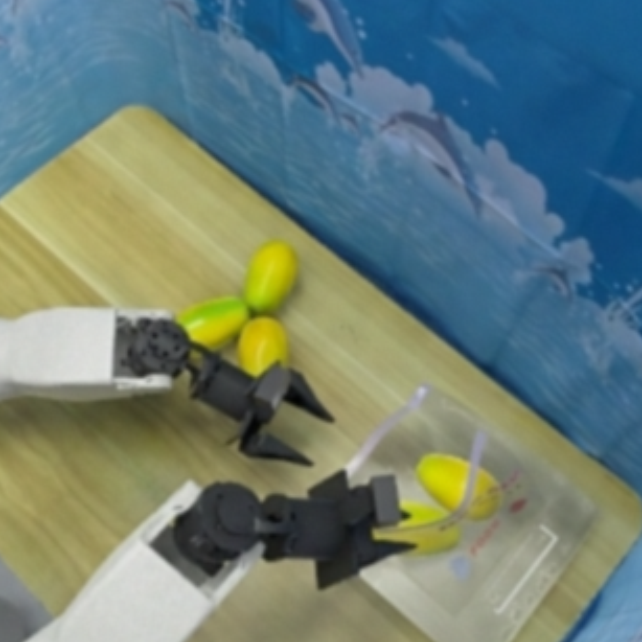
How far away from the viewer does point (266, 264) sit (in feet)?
3.732

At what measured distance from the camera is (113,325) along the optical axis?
0.939m

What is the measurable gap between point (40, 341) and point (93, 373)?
2.79 inches

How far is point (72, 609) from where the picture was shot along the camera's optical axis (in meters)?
0.712

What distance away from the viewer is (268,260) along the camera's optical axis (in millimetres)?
1139

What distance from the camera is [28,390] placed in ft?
3.112

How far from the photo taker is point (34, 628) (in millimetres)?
1694

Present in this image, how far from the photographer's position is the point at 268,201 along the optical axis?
1270 millimetres

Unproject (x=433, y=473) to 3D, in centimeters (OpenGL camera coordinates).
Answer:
(14.0, -19.0, -100.5)

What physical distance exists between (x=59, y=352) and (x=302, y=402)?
0.286 m

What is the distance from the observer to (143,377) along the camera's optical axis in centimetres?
96.0

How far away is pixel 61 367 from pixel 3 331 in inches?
3.46

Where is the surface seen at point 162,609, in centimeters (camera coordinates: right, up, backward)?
(-13.5, -24.7, -70.5)
